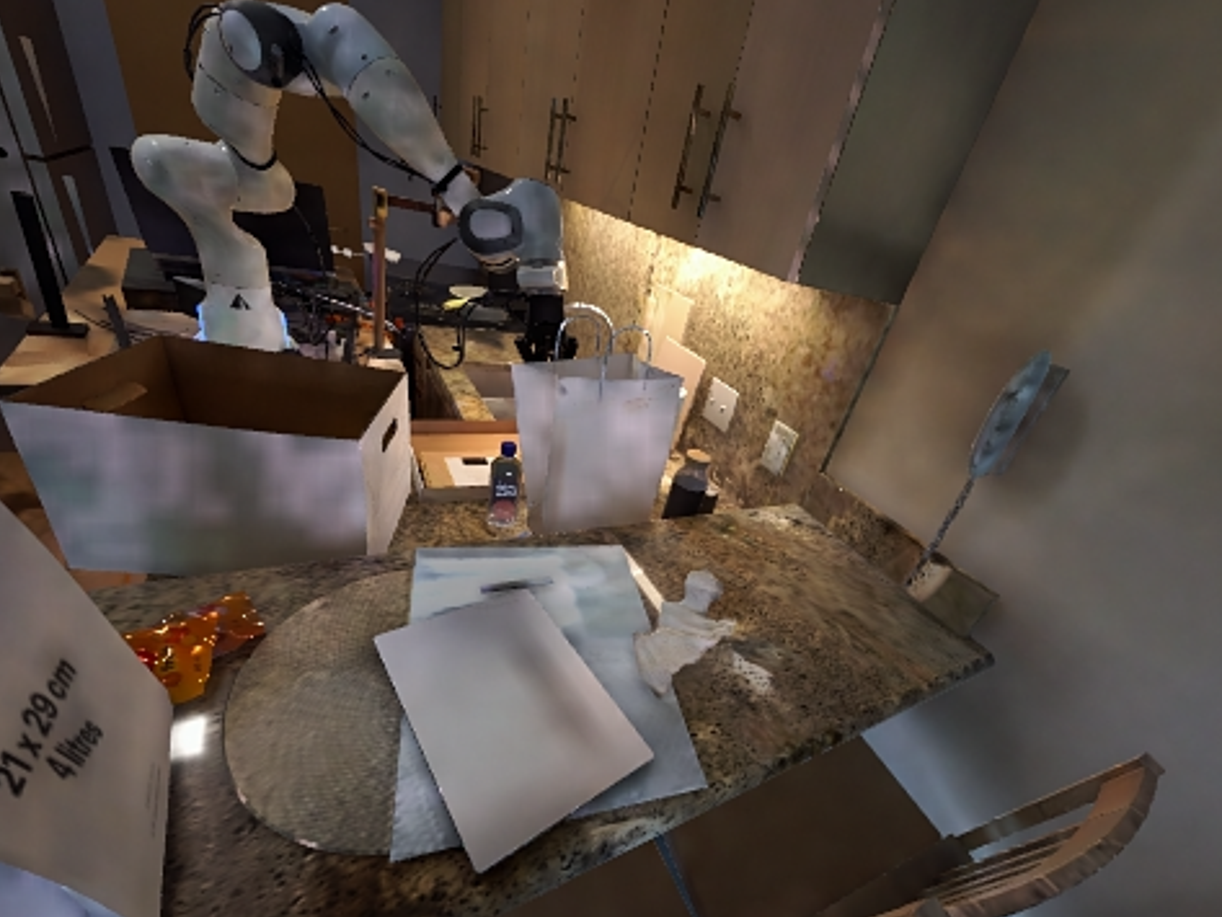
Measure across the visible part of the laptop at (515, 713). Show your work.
True size ≈ 19.8 cm
Opposite edges: (423, 758), (594, 676)
Size in pixels = √((594 − 423)² + (758 − 676)²) = 190 px
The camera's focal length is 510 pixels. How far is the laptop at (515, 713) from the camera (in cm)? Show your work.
Depth = focal length × true size / size in pixels = 510 × 19.8 / 190 = 53.1 cm
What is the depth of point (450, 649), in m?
0.610
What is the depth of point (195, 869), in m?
0.403
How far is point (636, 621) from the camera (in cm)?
73.8
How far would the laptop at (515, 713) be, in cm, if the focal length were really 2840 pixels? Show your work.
Depth = focal length × true size / size in pixels = 2840 × 19.8 / 190 = 296.0 cm
